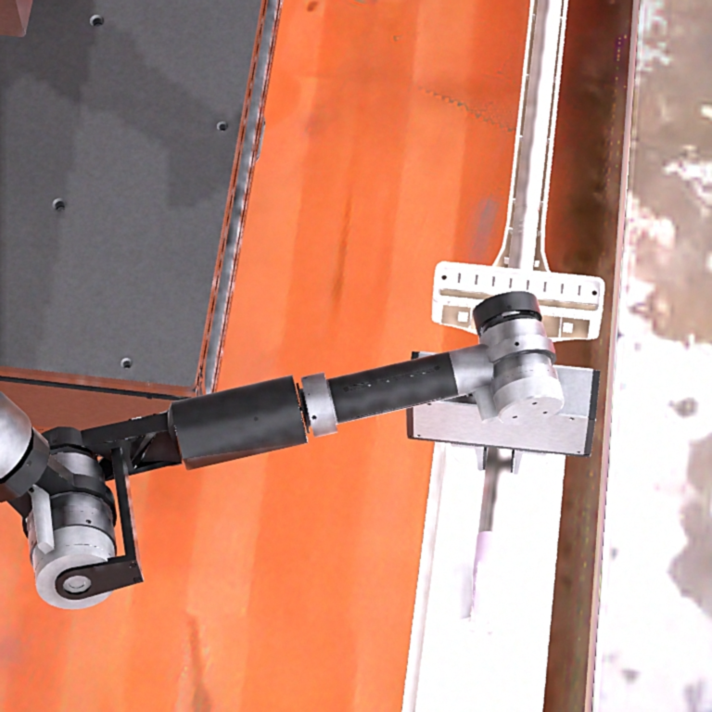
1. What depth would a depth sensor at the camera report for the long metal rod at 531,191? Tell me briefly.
Depth: 8.1 ft.
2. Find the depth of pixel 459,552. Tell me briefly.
Depth: 7.7 ft.
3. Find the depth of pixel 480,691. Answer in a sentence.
I'd estimate 7.4 ft.
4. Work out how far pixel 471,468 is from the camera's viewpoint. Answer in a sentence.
That's 7.9 ft.
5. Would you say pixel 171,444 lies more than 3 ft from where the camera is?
Yes.
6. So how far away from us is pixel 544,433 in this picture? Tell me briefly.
Around 7.3 ft.
